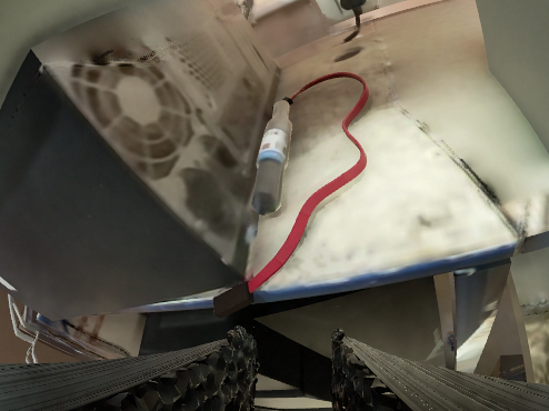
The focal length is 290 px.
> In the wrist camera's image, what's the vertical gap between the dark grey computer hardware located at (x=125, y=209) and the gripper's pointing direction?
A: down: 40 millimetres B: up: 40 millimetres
B
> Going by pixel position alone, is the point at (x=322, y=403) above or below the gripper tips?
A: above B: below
B
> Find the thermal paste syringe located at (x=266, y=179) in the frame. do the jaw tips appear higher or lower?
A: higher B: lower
B
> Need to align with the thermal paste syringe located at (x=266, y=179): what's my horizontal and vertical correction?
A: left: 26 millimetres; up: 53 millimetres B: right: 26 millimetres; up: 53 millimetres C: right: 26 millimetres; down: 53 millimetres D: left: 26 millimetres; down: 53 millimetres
A
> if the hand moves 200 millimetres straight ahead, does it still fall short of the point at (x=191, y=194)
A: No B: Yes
A
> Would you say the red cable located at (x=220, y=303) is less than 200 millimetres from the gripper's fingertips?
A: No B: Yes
B
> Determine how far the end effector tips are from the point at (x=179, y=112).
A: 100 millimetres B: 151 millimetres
B
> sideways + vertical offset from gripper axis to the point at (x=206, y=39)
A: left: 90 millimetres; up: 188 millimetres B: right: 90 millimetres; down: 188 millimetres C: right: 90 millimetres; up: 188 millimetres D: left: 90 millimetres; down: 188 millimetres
A
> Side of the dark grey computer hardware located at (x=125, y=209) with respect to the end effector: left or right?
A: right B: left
B
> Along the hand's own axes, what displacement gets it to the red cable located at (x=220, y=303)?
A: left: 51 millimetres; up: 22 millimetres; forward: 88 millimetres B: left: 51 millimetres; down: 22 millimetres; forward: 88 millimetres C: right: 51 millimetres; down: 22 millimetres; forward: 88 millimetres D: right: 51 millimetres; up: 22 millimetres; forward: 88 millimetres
B
